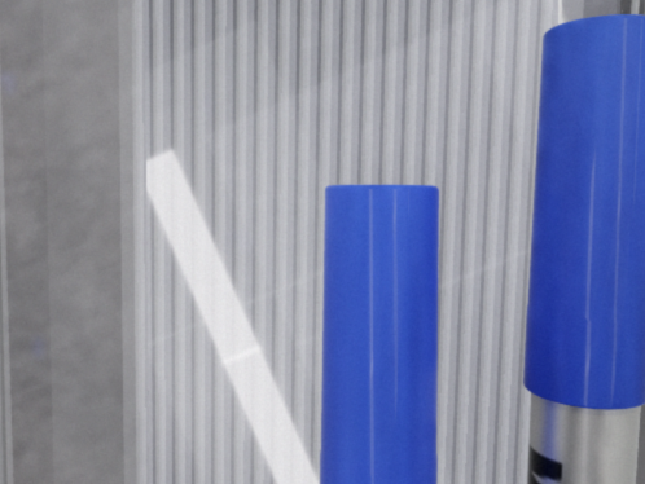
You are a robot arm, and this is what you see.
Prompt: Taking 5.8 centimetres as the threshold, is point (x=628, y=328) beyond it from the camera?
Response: yep

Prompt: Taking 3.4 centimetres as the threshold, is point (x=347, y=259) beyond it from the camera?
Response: yep

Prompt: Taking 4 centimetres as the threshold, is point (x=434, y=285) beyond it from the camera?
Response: yep

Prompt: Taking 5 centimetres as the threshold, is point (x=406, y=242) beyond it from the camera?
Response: yep

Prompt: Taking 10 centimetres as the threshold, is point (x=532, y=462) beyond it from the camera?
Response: nope

